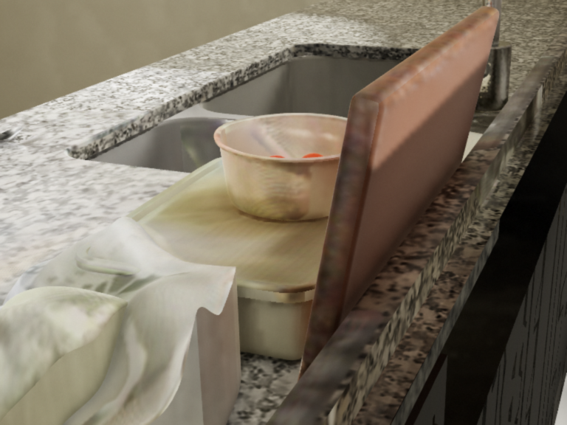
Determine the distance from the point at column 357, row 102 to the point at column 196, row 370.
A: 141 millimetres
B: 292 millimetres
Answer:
A
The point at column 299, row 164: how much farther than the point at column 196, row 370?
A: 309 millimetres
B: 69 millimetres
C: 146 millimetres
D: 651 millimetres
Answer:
C
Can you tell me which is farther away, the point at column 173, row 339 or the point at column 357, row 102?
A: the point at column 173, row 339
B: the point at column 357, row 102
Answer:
A
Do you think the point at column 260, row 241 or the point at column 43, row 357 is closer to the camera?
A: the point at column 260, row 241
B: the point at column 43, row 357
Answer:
B
